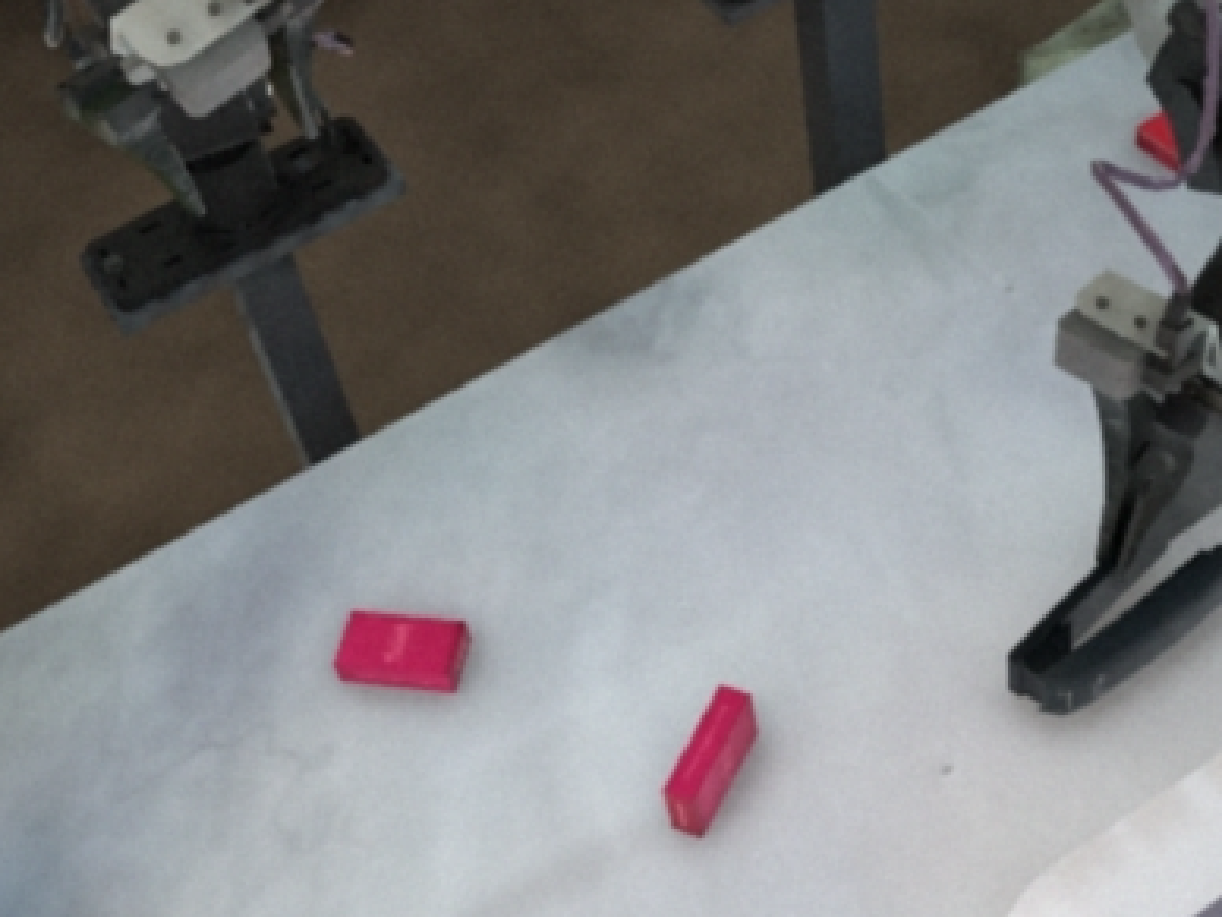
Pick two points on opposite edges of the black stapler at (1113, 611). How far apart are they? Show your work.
True size ≈ 5.2 cm
Edge pixels: (1082, 580), (1158, 656)
Size in pixels = √((1158 − 1082)² + (656 − 580)²) = 107 px
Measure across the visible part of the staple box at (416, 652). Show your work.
True size ≈ 7.0 cm
Edge pixels: (340, 644), (465, 658)
Size in pixels = √((465 − 340)² + (658 − 644)²) = 126 px
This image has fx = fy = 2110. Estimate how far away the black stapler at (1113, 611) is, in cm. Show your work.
Distance = focal length × true size ÷ size in pixels = 2110 × 5.2 ÷ 107 = 102.5 cm
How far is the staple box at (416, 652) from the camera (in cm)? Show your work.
Distance = focal length × true size ÷ size in pixels = 2110 × 7.0 ÷ 126 = 117.2 cm
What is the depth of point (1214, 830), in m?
0.695
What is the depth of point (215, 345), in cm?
220.9
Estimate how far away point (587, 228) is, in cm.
220.5
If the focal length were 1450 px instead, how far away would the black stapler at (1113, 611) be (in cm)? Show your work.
Distance = focal length × true size ÷ size in pixels = 1450 × 5.2 ÷ 107 = 70.5 cm
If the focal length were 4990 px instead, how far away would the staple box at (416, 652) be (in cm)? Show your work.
Distance = focal length × true size ÷ size in pixels = 4990 × 7.0 ÷ 126 = 277.2 cm
